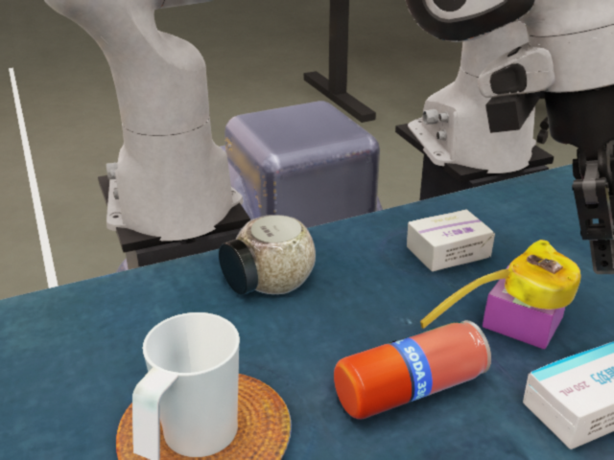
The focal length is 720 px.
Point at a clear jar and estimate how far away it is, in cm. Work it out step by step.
Location: (292, 241)
Edges: (265, 215), (293, 289)
Apparent size = sqrt((293 - 265)**2 + (289 - 215)**2) = 79 px
Physical size ~ 9.5 cm
Distance from the camera = focal length * physical size / apparent size = 720 * 9.5 / 79 = 86.6 cm
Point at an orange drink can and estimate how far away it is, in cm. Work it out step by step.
Location: (382, 386)
Edges: (337, 393), (488, 343)
Apparent size = sqrt((488 - 337)**2 + (393 - 343)**2) = 159 px
Physical size ~ 15.2 cm
Distance from the camera = focal length * physical size / apparent size = 720 * 15.2 / 159 = 68.8 cm
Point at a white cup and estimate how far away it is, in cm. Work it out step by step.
Location: (199, 414)
Edges: (184, 454), (187, 313)
Apparent size = sqrt((187 - 184)**2 + (454 - 313)**2) = 141 px
Physical size ~ 12.1 cm
Distance from the camera = focal length * physical size / apparent size = 720 * 12.1 / 141 = 61.8 cm
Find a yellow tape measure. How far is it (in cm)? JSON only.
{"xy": [532, 282], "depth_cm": 72.1}
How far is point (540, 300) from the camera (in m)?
0.719
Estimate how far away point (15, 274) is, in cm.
211.8
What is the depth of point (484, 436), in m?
0.647
